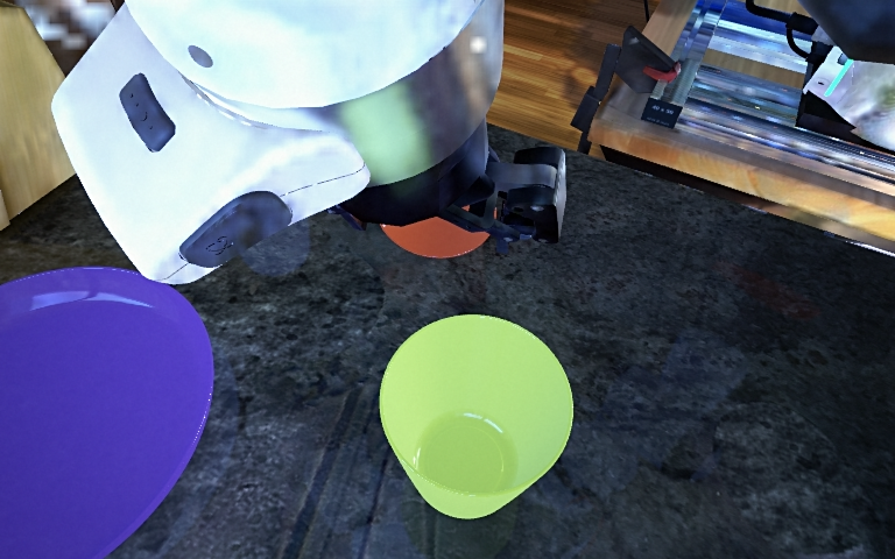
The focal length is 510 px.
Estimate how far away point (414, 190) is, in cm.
17.8
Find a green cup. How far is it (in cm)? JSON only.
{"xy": [514, 395], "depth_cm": 25.4}
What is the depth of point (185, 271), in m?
0.143
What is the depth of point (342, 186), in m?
0.140
